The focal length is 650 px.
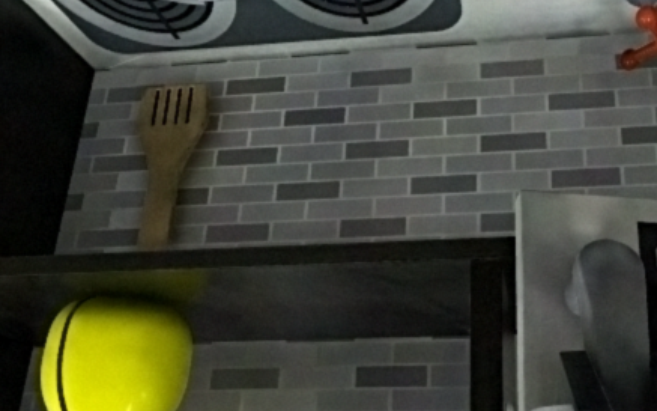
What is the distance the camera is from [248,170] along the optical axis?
1.527ft

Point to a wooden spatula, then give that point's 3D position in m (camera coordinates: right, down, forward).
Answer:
(176, 125), at (-0.097, -0.051, 0.482)

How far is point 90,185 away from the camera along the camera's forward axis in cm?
49.9

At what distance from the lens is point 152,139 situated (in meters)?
0.483

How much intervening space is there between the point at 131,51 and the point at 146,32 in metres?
0.028

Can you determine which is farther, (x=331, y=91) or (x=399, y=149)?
(x=331, y=91)

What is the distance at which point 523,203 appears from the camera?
19.6 centimetres

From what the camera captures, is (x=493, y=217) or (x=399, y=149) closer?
(x=493, y=217)

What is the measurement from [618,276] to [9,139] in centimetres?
40.5

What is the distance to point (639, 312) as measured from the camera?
15.1 cm

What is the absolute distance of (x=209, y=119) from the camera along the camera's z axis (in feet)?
1.620

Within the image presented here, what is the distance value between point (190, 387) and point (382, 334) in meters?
0.123

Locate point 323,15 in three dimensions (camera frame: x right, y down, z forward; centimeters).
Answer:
(0.2, -12.2, 45.5)

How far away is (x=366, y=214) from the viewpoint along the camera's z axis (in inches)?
16.68

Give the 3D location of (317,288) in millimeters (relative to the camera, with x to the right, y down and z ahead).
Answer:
(-3, 39, 306)

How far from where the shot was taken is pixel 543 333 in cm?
17.7

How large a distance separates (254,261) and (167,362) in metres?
0.076
